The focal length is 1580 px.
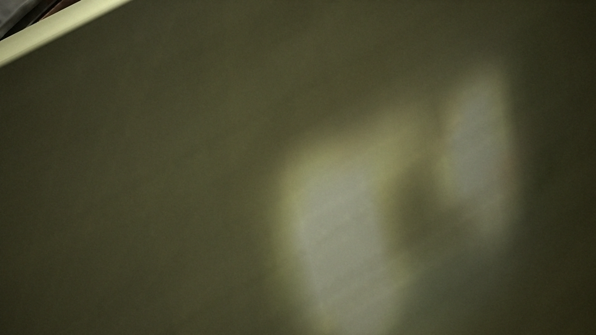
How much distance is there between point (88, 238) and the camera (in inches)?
15.73

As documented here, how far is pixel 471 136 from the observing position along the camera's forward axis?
1.531 ft

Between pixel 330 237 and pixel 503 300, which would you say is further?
pixel 503 300

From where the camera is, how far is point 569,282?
523 mm

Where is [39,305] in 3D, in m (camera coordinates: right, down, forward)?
(-0.065, 0.035, 0.399)

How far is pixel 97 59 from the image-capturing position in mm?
379

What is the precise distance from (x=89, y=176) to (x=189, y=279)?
4.9 centimetres

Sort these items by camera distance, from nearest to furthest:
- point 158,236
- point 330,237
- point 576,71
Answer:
point 158,236, point 330,237, point 576,71

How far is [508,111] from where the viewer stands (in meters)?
0.472

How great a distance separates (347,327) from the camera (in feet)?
1.540

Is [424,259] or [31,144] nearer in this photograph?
[31,144]

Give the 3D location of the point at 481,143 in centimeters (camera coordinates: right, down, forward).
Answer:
(5.5, -0.7, 47.0)

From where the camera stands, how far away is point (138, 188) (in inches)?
15.84

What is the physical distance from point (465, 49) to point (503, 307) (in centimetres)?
10.0

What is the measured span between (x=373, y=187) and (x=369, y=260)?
0.080 feet

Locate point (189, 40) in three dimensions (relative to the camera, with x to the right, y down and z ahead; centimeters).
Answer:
(-2.7, -3.2, 39.3)

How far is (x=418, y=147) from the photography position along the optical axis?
0.456 meters

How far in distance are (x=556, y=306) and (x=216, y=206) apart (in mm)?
154

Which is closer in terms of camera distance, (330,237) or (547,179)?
(330,237)

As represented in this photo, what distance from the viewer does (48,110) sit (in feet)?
1.236

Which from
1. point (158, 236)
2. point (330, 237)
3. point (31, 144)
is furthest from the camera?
point (330, 237)

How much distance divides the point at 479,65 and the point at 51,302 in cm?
14.3

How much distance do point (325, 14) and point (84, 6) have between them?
69 mm
